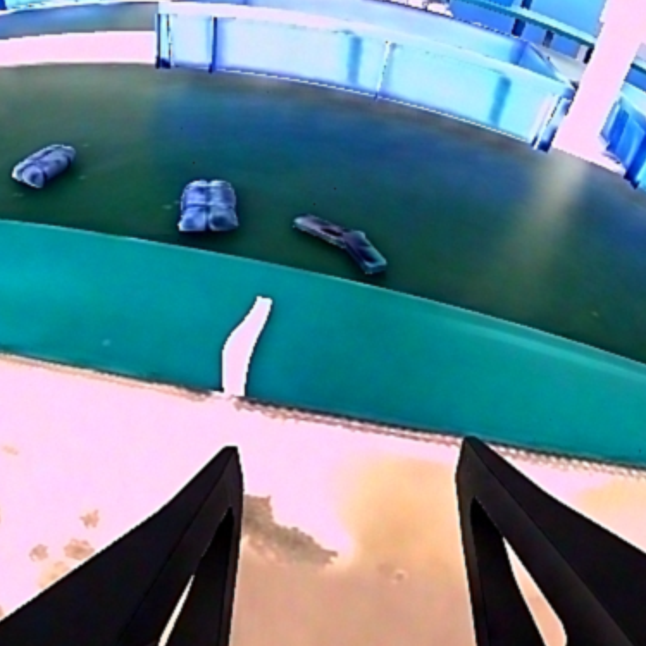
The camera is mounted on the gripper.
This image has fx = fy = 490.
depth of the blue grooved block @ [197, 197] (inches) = 11.9
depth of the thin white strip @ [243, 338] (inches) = 8.8
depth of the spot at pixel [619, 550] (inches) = 2.2
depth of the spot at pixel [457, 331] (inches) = 9.9
